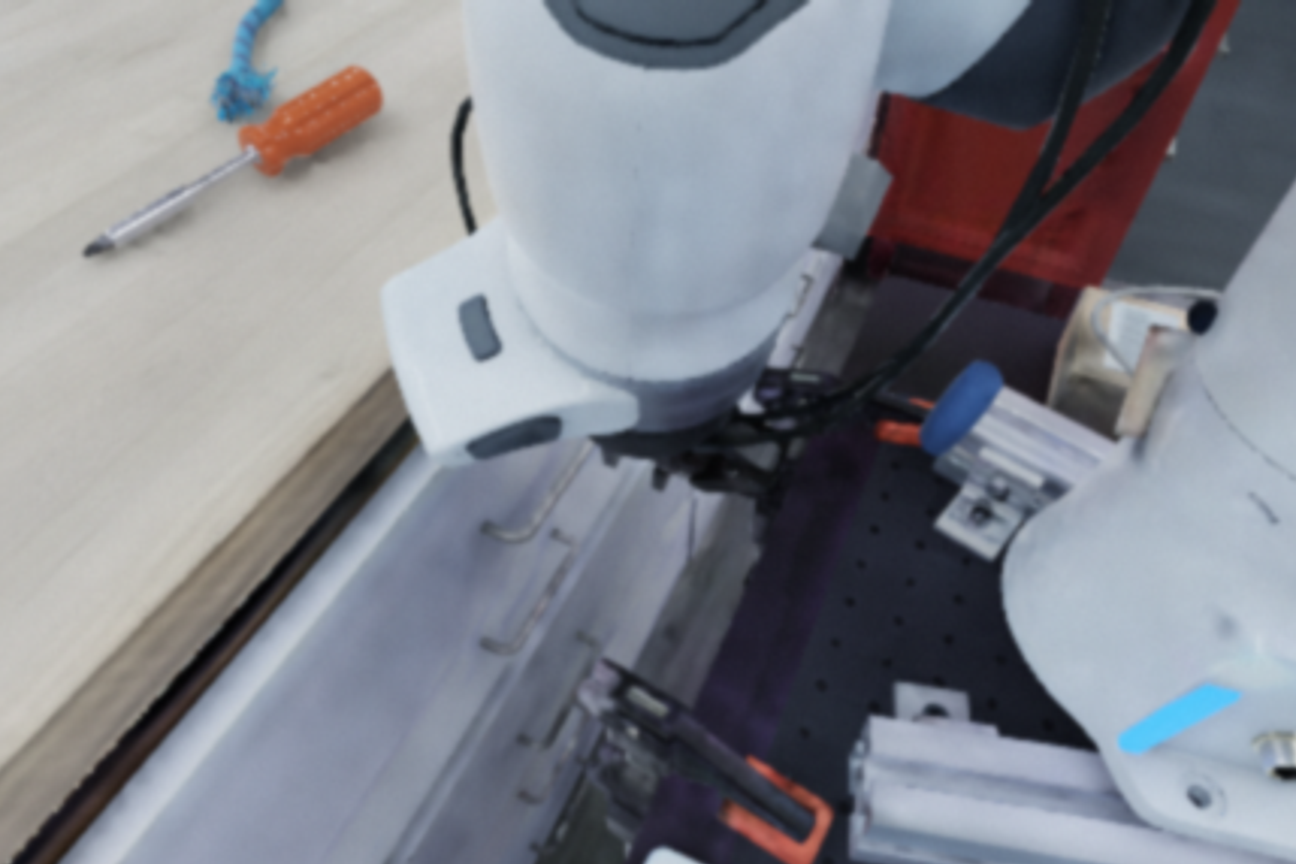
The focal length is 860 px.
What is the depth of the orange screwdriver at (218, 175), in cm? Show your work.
Actual size ~ 18.4 cm
Endpoints: (87, 256), (374, 81)
Apparent size = sqrt((374 - 87)**2 + (256 - 81)**2) = 336 px
Depth = focal length * actual size / apparent size = 860 * 18.4 / 336 = 47.1 cm
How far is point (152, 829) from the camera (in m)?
0.299
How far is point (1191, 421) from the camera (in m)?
0.282
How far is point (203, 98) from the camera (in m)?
0.555
